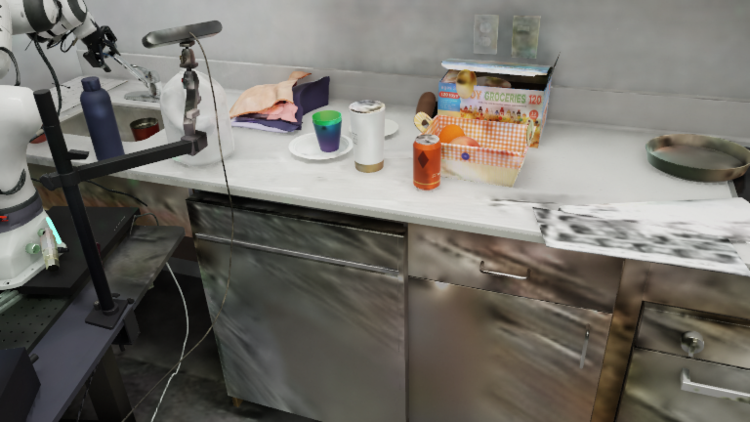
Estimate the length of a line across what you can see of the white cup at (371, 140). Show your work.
Actual span ≈ 7.6 cm
Edge pixels: (352, 140), (383, 140)
Apparent span = 383 - 352 = 31 px
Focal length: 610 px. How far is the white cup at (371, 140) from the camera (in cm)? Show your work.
Depth = focal length * actual span / apparent span = 610 * 7.6 / 31 = 149.5 cm
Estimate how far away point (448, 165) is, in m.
1.459
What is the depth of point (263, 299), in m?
1.642
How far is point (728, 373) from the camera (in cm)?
126.5
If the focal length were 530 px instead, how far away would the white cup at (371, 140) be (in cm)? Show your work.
Depth = focal length * actual span / apparent span = 530 * 7.6 / 31 = 129.9 cm
